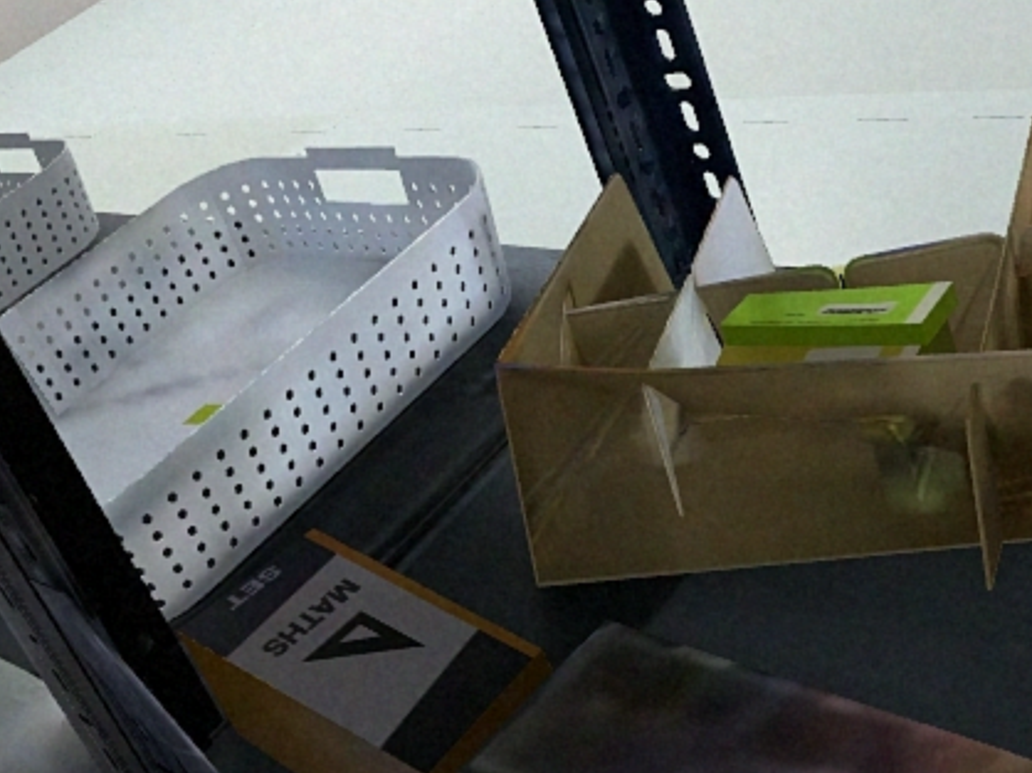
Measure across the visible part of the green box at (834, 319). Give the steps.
Real size: about 8.2 cm
Endpoints: (721, 327), (952, 312)
Size in pixels = sqrt((952 - 721)^2 + (327 - 312)^2) = 231 px
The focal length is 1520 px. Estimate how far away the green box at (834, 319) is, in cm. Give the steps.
Distance = focal length * real size / size in pixels = 1520 * 8.2 / 231 = 54.0 cm
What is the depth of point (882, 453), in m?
0.527
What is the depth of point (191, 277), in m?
0.985
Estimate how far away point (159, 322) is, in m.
0.970
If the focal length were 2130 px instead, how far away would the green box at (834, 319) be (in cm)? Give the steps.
Distance = focal length * real size / size in pixels = 2130 * 8.2 / 231 = 75.6 cm
